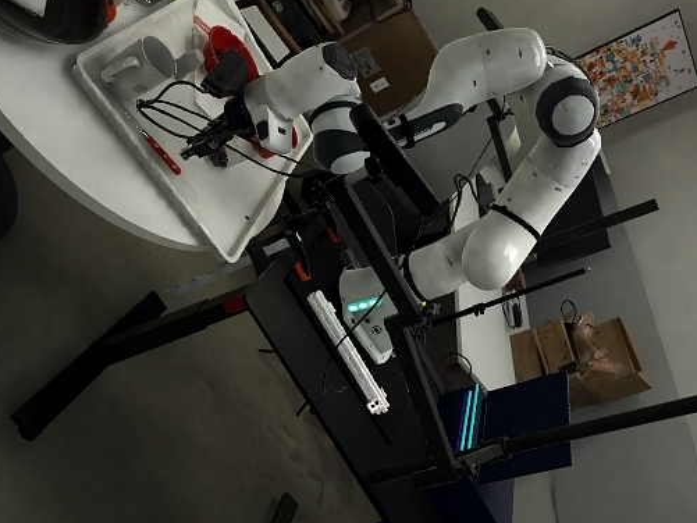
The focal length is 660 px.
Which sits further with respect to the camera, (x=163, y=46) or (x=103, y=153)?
(x=163, y=46)

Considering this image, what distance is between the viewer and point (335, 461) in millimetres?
2683

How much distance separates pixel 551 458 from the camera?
141.1 centimetres

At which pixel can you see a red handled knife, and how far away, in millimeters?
(152, 143), 1215 millimeters

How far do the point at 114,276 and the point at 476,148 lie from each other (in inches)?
58.88

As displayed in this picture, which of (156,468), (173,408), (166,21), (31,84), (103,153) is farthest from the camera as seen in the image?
(173,408)

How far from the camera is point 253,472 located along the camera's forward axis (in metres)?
2.239

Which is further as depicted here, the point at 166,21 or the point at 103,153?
the point at 166,21

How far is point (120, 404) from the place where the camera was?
187.2 cm

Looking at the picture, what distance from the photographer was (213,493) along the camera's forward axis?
80.63 inches

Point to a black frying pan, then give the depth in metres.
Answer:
(63,14), 1.149 metres

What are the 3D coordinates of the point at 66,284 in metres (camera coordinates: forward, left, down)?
(1.865, 0.789, 0.065)

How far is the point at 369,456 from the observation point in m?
1.373

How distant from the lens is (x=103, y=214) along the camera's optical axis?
1.094m

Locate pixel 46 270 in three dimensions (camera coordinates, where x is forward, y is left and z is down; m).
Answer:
(1.827, 0.825, 0.026)

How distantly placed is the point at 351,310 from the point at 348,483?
153.6cm

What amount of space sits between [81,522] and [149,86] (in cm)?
110.7

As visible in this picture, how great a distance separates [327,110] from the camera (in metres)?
1.113

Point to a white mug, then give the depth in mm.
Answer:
(152, 54), 1213 mm

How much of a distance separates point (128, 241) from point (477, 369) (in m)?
1.267
